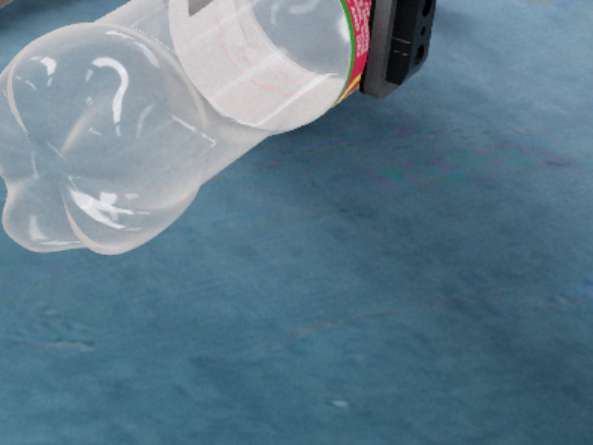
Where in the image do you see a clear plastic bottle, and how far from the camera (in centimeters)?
(117, 132), 57.5 centimeters

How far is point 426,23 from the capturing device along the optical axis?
678 millimetres

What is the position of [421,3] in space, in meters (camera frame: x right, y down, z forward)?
(0.037, -0.065, 0.669)

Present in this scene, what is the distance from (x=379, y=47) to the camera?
0.675 m

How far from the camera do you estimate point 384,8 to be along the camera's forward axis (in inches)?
26.34

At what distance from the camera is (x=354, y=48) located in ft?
2.191

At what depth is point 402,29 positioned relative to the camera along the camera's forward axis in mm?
674

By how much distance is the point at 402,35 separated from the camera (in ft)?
2.213

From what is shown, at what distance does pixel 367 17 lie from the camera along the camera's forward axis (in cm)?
67.3

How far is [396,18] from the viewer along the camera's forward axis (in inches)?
26.50

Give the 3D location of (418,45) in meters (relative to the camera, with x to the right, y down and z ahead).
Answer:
(0.037, -0.053, 0.679)
